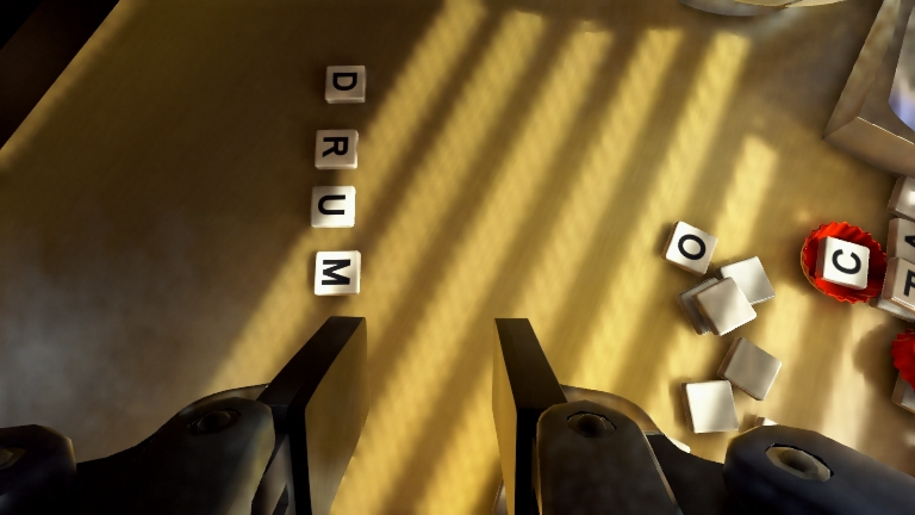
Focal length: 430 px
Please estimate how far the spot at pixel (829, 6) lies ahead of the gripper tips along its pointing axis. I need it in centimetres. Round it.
16 cm more.
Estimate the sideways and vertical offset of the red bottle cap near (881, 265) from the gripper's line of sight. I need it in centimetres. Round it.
The offset is 18 cm to the right and 0 cm up.
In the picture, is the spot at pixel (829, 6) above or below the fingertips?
In the picture, the spot at pixel (829, 6) is above the fingertips.
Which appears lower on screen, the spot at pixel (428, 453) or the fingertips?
In the picture, the spot at pixel (428, 453) appears lower than the fingertips.
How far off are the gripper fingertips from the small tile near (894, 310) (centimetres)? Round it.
Distance is 20 cm.
